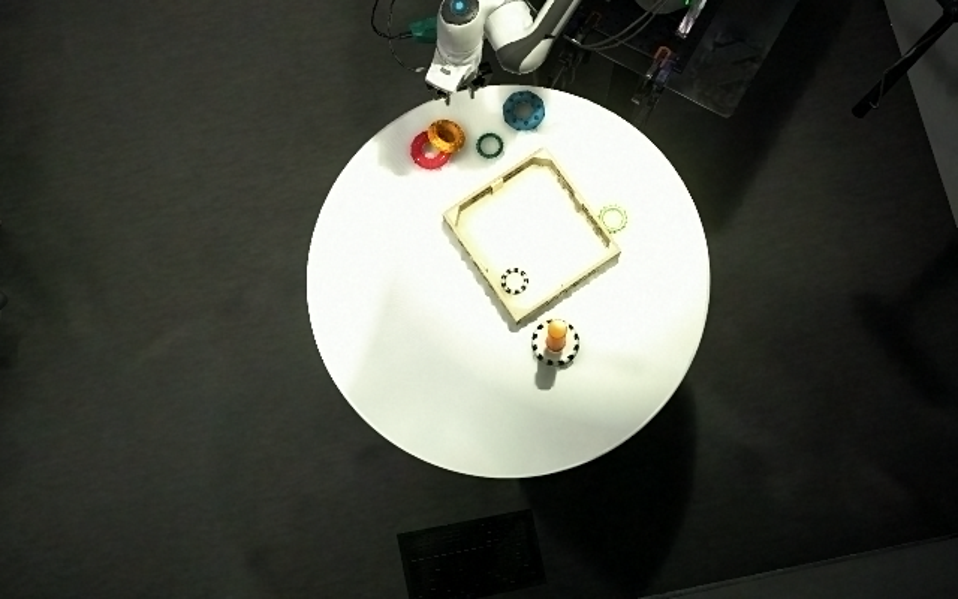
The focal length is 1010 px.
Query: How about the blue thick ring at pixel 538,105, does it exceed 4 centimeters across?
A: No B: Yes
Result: B
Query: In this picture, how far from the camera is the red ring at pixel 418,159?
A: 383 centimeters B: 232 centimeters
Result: B
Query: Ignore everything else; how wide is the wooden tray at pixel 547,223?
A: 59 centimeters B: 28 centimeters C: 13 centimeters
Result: B
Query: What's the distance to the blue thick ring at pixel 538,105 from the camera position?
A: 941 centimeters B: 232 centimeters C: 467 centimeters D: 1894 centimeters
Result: B
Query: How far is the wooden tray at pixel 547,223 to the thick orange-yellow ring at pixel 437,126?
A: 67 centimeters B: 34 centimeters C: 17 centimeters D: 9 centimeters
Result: B
